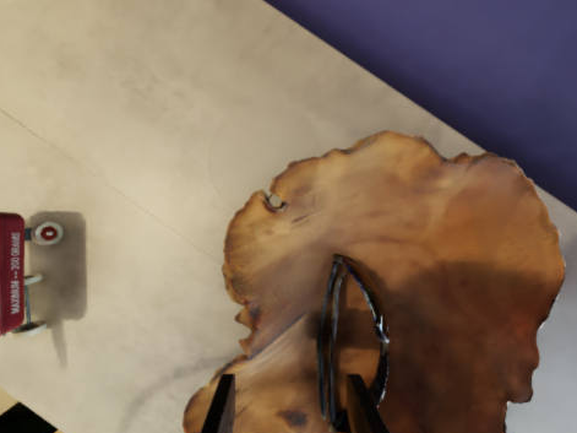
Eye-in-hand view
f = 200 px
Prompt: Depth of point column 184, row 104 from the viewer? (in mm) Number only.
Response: 186

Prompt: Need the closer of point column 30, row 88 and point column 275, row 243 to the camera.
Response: point column 275, row 243

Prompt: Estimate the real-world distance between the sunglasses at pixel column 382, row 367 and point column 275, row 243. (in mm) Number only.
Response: 117

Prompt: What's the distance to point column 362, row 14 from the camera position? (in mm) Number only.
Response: 169

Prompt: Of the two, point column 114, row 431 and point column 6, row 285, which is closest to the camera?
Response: point column 6, row 285

